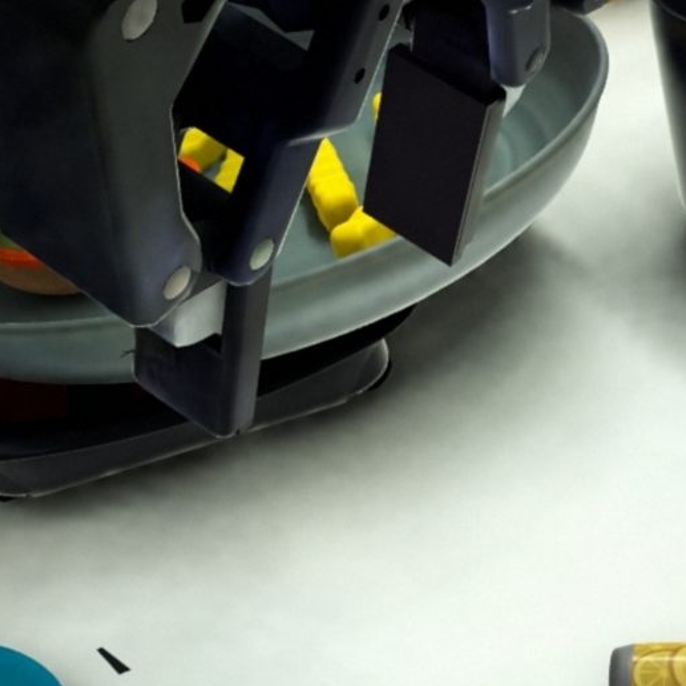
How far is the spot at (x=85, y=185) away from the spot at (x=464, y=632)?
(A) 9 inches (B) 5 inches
A
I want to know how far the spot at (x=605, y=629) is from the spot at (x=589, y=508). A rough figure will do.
2 inches.
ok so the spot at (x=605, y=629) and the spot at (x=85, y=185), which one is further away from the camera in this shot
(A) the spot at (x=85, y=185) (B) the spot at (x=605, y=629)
B
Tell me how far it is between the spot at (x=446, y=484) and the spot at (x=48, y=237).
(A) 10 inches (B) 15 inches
A
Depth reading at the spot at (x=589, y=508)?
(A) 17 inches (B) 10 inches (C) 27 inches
A
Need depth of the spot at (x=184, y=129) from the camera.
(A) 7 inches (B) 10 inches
B
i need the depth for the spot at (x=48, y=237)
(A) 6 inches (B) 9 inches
B
